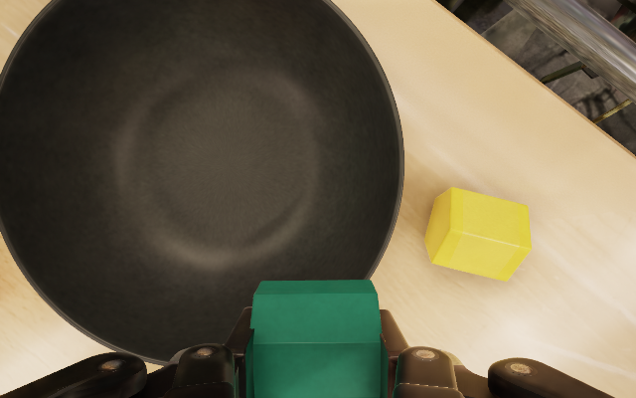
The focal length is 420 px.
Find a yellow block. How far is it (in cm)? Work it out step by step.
Pixel: (500, 236)
Opposite edges: (429, 221), (531, 247)
Apparent size = sqrt((531 - 429)**2 + (247 - 221)**2) = 105 px
Real size ~ 5.1 cm
Distance from the camera = focal length * real size / apparent size = 420 * 5.1 / 105 = 20.4 cm
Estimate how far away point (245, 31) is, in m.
0.21
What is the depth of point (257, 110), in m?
0.23
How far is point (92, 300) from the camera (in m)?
0.19
